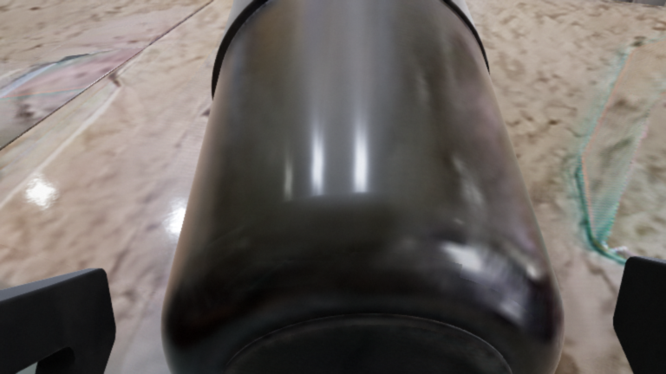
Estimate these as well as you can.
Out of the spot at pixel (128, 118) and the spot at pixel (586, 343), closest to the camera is the spot at pixel (586, 343).
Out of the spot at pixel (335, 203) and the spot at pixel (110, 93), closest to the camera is the spot at pixel (335, 203).
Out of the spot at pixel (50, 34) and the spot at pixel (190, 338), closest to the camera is the spot at pixel (190, 338).
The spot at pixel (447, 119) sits 0.089 m from the camera.
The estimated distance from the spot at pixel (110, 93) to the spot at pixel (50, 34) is 0.079 m.
